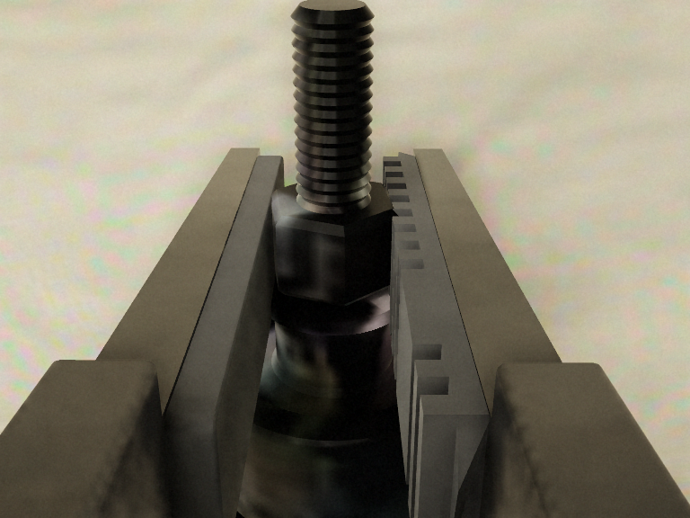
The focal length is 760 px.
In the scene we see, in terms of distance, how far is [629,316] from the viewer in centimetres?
11.9

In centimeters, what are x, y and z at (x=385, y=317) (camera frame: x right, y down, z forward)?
(0.4, 0.6, 7.7)

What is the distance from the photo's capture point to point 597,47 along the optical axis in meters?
0.103

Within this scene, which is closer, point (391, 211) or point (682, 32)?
point (391, 211)

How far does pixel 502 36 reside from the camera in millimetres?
103

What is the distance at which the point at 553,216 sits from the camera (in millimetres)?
112

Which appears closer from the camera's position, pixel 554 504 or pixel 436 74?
pixel 554 504

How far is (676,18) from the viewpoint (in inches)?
4.02

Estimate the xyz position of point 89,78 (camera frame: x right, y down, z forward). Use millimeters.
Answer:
(-36, -25, 106)

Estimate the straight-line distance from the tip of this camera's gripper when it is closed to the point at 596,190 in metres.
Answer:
0.041

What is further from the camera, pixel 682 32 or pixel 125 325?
pixel 682 32

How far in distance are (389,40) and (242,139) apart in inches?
0.98

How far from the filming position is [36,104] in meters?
0.108

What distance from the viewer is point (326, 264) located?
74 millimetres

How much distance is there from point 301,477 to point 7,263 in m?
0.067

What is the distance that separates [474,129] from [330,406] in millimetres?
48

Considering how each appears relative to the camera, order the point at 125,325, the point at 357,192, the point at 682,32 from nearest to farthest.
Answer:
1. the point at 125,325
2. the point at 357,192
3. the point at 682,32

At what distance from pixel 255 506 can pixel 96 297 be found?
52 mm

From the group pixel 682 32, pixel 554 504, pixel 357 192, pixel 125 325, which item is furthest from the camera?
pixel 682 32

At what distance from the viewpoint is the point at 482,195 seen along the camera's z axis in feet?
0.365

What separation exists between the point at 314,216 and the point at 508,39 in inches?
1.81

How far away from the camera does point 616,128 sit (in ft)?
0.354

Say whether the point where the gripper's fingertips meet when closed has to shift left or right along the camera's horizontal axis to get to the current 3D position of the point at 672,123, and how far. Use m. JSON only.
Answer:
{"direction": "right", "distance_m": 0.047}

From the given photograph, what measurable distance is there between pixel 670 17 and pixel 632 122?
0.014 meters

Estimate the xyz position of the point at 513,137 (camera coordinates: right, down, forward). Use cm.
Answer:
(2.4, -1.7, 10.8)

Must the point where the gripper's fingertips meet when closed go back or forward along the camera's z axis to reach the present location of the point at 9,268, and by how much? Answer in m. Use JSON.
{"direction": "forward", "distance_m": 0.023}

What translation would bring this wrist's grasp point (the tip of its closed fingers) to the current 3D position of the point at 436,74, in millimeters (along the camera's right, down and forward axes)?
(14, -18, 9)
